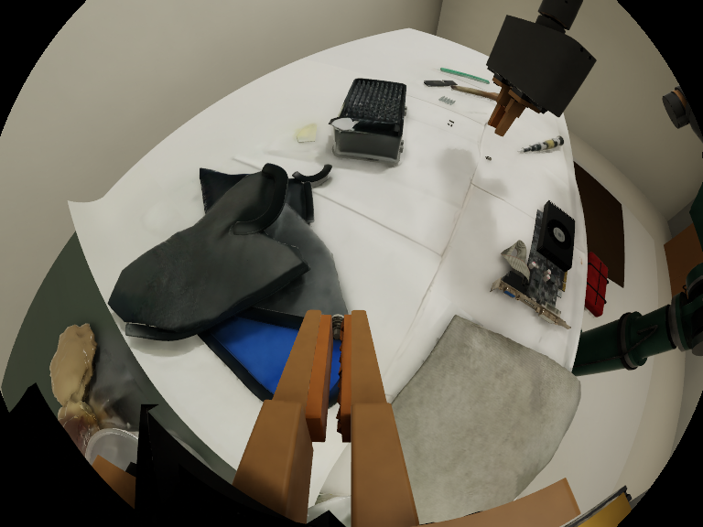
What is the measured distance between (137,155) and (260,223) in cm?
53.9

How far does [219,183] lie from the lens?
0.294m

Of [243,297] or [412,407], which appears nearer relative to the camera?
[412,407]

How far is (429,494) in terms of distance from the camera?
0.503ft

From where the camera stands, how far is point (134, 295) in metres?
0.157

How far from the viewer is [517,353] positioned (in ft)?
0.676

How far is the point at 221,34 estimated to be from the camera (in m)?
0.433

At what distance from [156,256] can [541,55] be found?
1.383 feet

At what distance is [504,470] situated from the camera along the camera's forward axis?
0.156 metres

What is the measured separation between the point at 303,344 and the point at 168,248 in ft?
0.746

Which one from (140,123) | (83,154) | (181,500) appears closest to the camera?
(181,500)

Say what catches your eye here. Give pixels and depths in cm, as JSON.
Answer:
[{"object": "black rectangular case", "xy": [372, 139], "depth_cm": 29.2}, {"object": "black fan heatsink cover", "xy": [555, 250], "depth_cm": 25.4}, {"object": "graphics card board", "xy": [535, 293], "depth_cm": 24.8}]

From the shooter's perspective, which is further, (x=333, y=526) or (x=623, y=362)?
(x=623, y=362)

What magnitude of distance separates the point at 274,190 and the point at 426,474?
31.3 centimetres

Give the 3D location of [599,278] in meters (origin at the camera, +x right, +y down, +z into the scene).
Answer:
(1.504, 0.092, 1.048)

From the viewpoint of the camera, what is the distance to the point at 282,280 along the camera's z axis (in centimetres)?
22.6

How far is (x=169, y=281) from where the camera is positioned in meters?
0.181

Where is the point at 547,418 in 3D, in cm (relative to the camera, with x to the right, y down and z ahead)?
(20.0, 15.8, 17.4)
